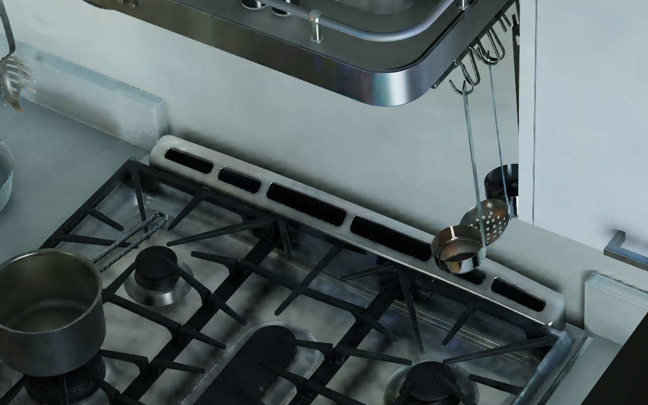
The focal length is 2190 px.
**How far into the scene is the steel ladle at (455,247), counting from the camera? (Unit: meters)**
2.71m or so.

**camera to the steel slotted skimmer at (488,205) distance pls
(Unit: meters)**
Depth: 2.75m.

**is pixel (276,345) closer than 1.4m to the camera**
No

